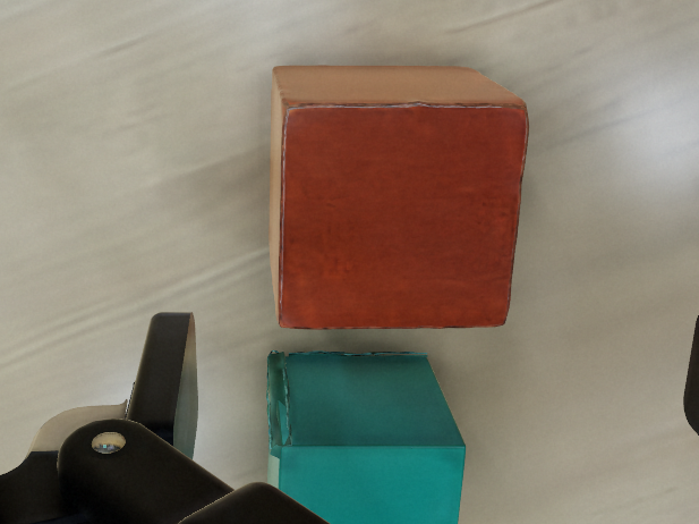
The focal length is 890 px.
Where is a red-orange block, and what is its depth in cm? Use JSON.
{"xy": [442, 179], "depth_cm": 18.2}
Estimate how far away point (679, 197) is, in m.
0.24
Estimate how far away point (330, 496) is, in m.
0.21
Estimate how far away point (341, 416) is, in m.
0.22
